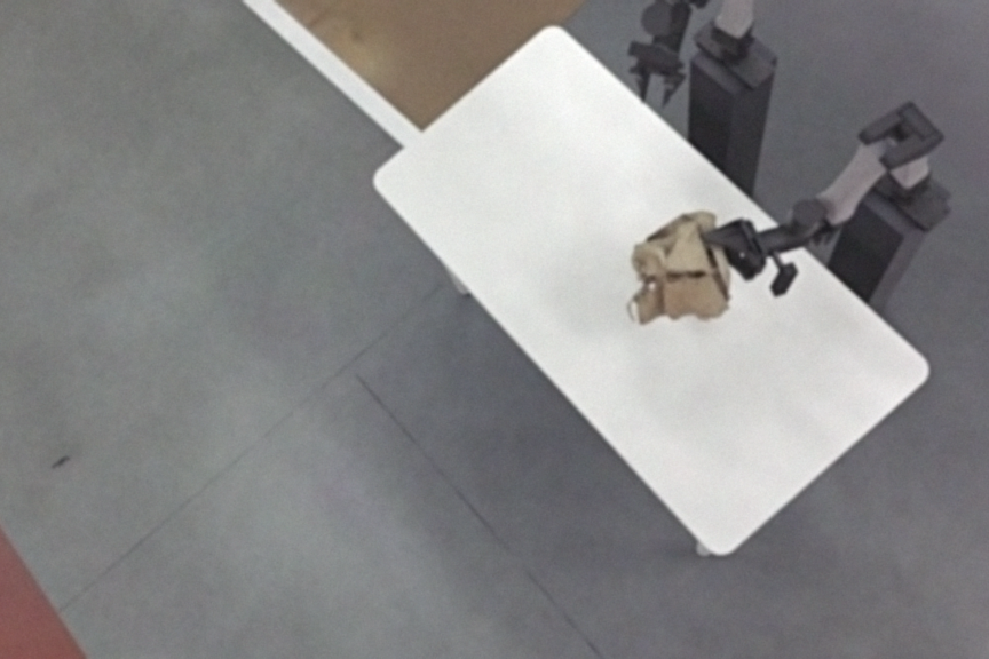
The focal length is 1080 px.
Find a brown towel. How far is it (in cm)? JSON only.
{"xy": [687, 292], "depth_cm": 211.8}
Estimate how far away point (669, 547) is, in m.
3.005
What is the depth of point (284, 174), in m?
3.607
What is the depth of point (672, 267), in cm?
210.2
